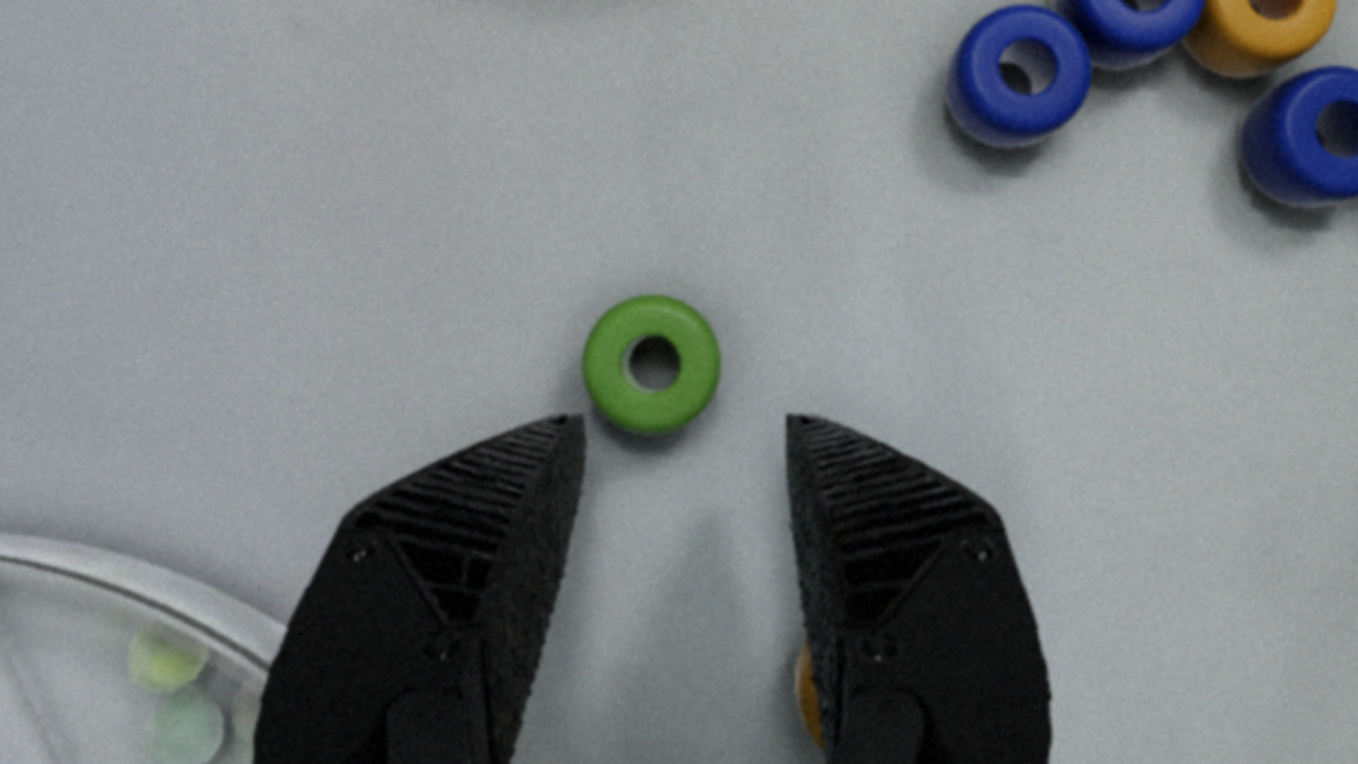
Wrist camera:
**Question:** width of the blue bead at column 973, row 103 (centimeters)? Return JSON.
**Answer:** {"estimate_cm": 3.0}

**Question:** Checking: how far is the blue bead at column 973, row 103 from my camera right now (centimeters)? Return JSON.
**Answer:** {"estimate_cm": 22.3}

